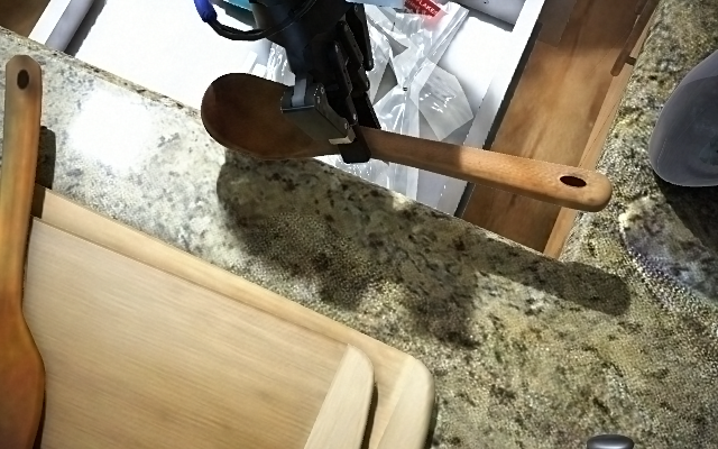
Can you tell how far the clear plastic wrapper at x=434, y=100 is from the camera (cm)?
124.0
Of the wooden spoon at x=549, y=185 and the clear plastic packaging at x=403, y=98, is the latter farther from the camera?
yes
How far does pixel x=189, y=281 lie from the point of view of this shot (cm)?
101.4
Work out how far pixel x=26, y=8 is from the camera's viewpoint. I need it in cm.
208.9
Which is nearer in depth, pixel x=460, y=241 or pixel x=236, y=61?
pixel x=460, y=241
What depth would a depth sensor at the camera report for pixel x=376, y=432 (cm)?
99.9
Please determine how far apart the clear plastic packaging at x=403, y=98 and the clear plastic wrapper at x=434, y=100 are. I need it in cm.
2.9
How far is pixel x=355, y=397 from me, looking through this camera (cm)?
99.0
